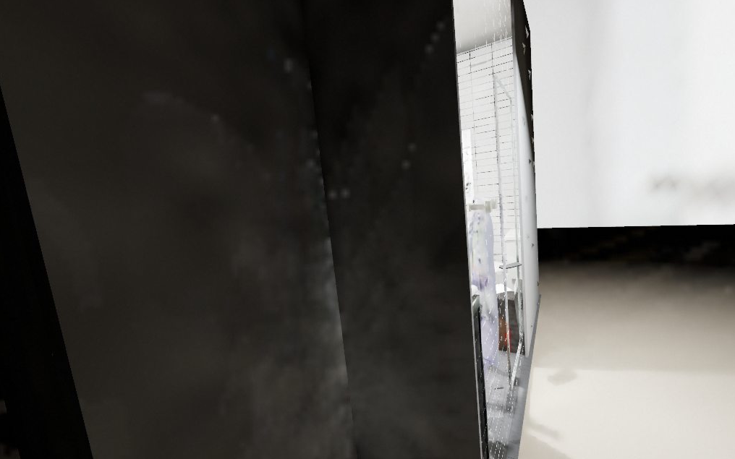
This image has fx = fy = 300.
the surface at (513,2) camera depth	1968 millimeters
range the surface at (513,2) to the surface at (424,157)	1848 millimeters
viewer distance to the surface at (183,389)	675 millimeters
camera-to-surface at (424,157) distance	877 millimeters
